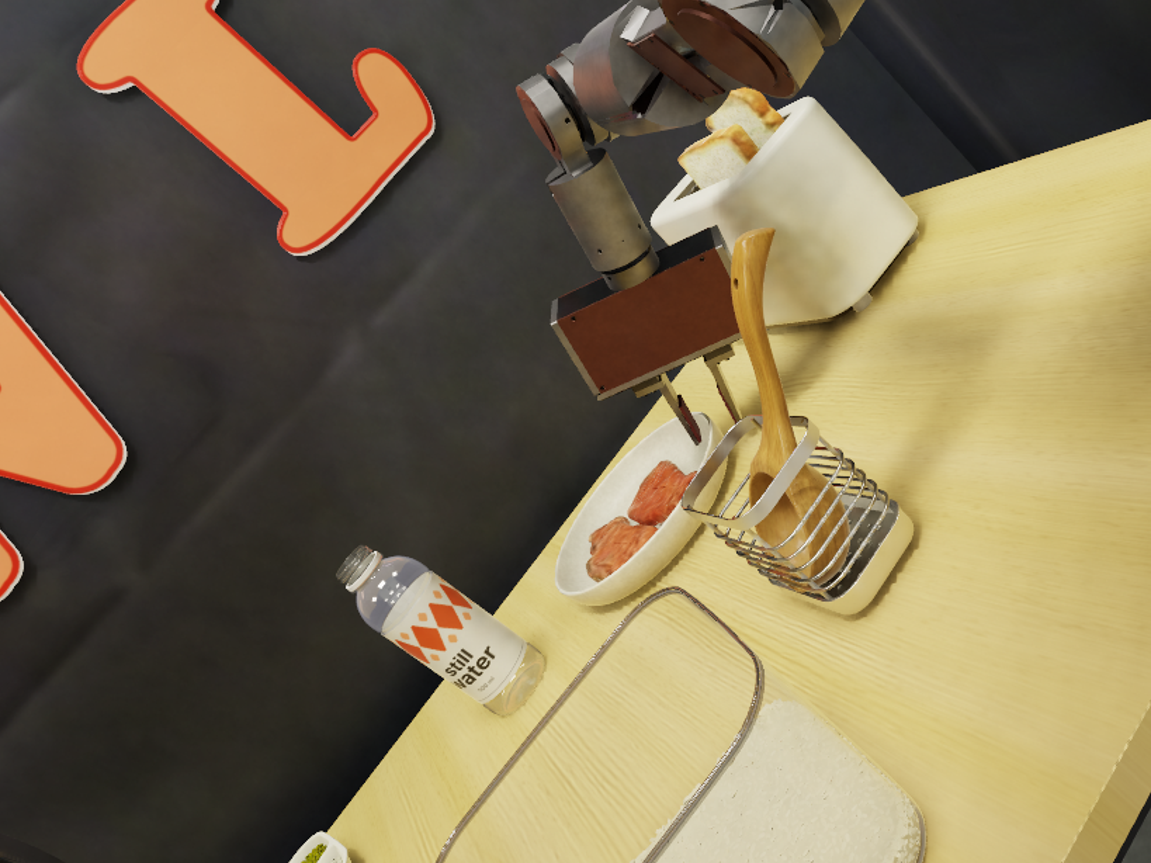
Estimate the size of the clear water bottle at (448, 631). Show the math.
Physical size ~ 19.6 cm
Edges: (345, 560), (533, 691)
Apparent size = sqrt((533 - 345)**2 + (691 - 560)**2) = 229 px
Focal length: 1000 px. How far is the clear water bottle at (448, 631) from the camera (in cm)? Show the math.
Distance from the camera = focal length * physical size / apparent size = 1000 * 19.6 / 229 = 85.6 cm
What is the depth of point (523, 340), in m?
1.16
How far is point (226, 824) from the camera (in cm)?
104.0
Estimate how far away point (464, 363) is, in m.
1.13
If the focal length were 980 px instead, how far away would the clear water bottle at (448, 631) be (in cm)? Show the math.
Distance from the camera = focal length * physical size / apparent size = 980 * 19.6 / 229 = 83.9 cm
